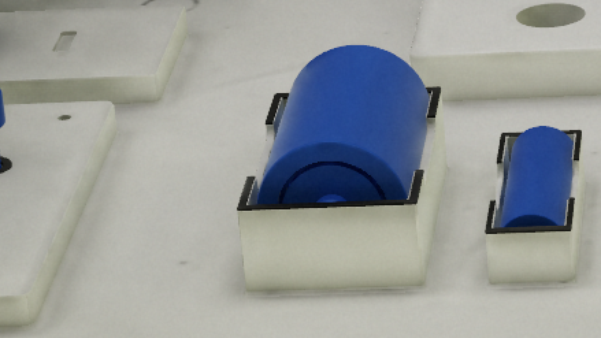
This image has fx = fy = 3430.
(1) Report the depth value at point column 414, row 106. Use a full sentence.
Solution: From where the picture was taken, point column 414, row 106 is about 759 mm away.
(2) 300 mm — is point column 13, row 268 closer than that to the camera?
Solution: nope
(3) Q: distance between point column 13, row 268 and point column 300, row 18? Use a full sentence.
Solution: The direct distance between point column 13, row 268 and point column 300, row 18 works out to 176 mm.
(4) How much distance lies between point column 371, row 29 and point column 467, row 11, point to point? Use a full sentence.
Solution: Point column 371, row 29 and point column 467, row 11 are 40 mm apart.
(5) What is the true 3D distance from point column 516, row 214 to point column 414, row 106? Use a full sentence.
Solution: The Euclidean distance from point column 516, row 214 to point column 414, row 106 measures 47 mm.
